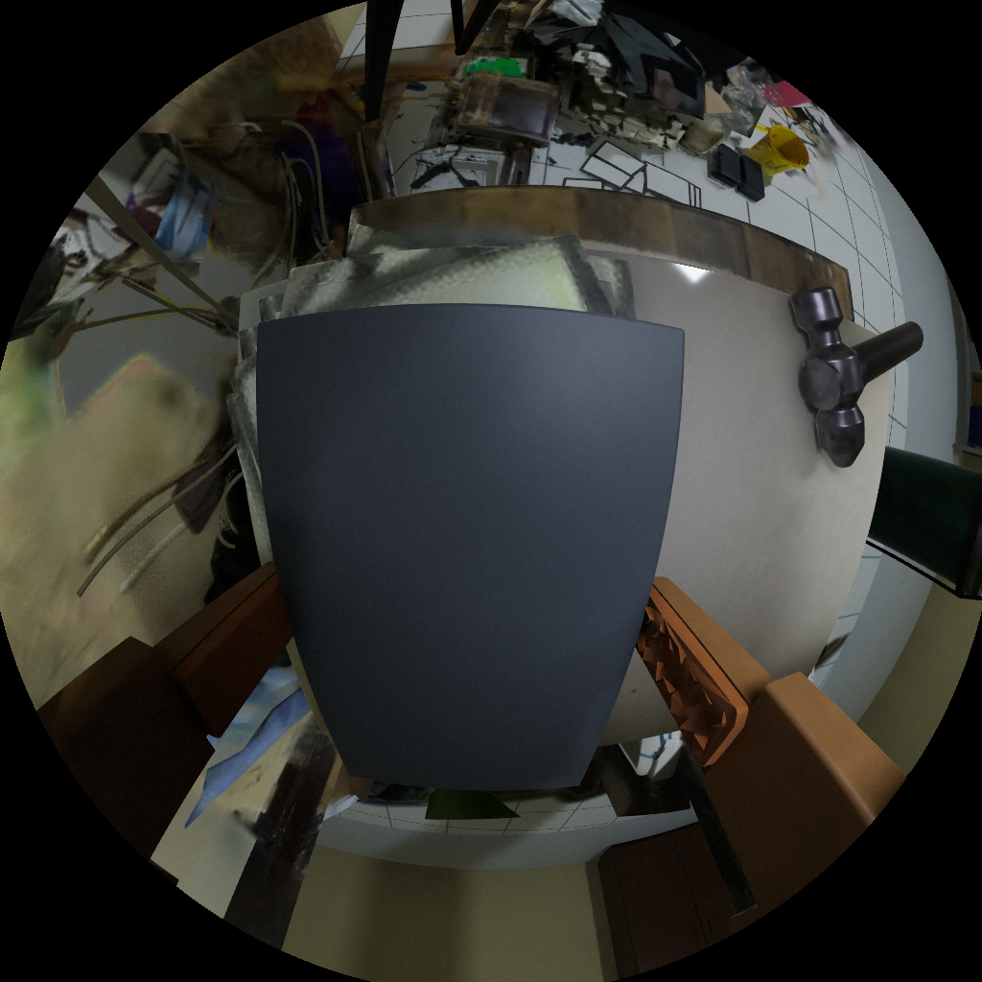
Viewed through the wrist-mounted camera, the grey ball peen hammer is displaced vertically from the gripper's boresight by 0.089 m up.
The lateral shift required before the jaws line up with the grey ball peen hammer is 0.144 m right.
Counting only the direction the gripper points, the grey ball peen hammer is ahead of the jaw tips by 0.046 m.
